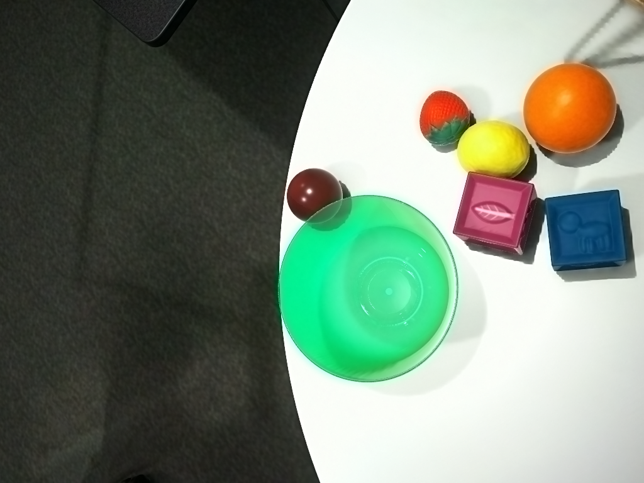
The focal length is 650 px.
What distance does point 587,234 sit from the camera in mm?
498

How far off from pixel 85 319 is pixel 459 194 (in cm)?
128.4

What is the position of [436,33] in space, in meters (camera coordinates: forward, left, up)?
(0.615, -0.109, 0.199)

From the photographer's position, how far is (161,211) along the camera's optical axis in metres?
1.580

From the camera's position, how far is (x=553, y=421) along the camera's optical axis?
21.20 inches

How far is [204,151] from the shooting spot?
5.105ft

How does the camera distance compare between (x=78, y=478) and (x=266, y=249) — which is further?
(x=78, y=478)

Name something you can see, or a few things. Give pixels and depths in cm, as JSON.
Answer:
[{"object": "small red fruit", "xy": [448, 126], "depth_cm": 56.0}, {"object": "blue cube", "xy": [578, 226], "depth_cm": 50.1}, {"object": "yellow toy lemon", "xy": [496, 149], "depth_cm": 52.8}, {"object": "green bowl", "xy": [391, 287], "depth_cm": 59.9}, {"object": "orange fruit", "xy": [575, 99], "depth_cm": 49.5}, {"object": "pink cube", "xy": [484, 208], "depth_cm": 52.8}]

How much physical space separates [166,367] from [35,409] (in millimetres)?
403

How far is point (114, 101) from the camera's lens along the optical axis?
1.667m

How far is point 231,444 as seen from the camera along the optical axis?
1448 mm

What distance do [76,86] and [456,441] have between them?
150.5 centimetres

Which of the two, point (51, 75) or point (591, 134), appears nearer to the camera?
point (591, 134)

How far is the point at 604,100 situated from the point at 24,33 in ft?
5.705

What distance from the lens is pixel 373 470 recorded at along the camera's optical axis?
1.923ft

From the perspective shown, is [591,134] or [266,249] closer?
[591,134]

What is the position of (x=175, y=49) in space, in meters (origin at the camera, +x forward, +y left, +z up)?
(1.618, 0.366, 0.480)

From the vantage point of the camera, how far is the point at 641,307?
0.526 metres
